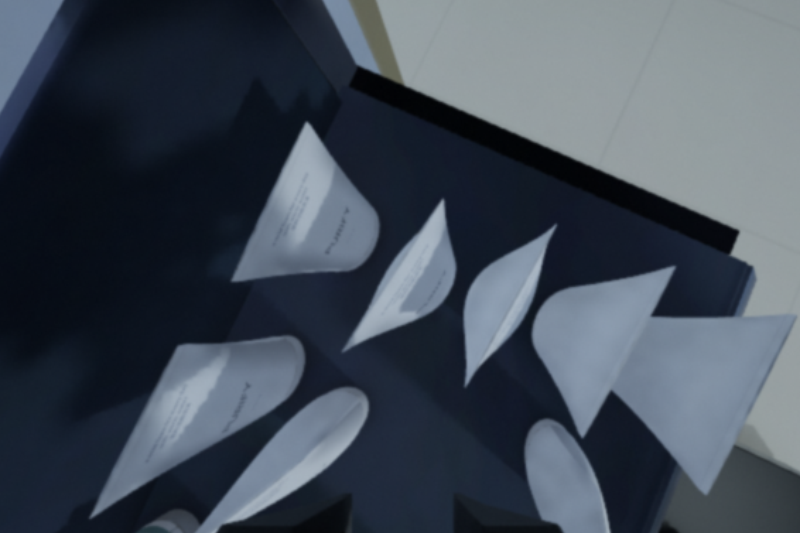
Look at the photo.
### How far must I push the gripper forward so the fingertips line up with the large white tube seen at <486, 320>? A rough figure will do.
4 centimeters.

### To have my jaws aim straight at the large white tube seen at <486, 320>, which way in my camera view: up or down?
Up.

### vertical offset of the spot at <259, 265> from the tool axis in the gripper's own frame? A rough figure will do.
9 centimeters up.

